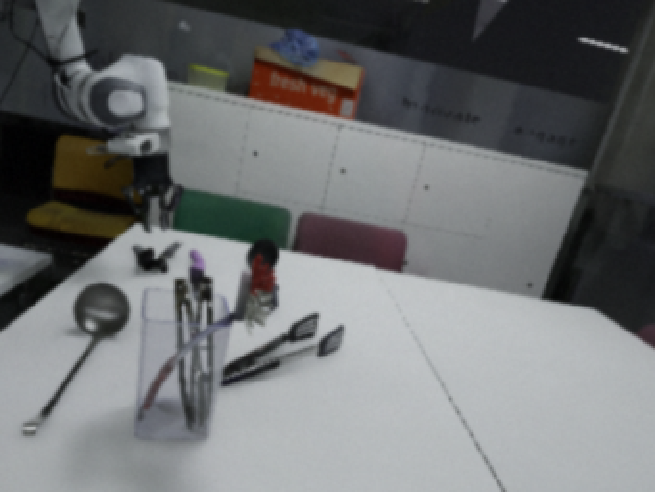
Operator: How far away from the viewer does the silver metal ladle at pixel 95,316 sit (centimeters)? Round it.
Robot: 87 cm
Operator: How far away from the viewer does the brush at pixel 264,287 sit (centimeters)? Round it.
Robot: 59 cm
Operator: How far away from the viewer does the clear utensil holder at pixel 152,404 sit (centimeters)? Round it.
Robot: 60 cm
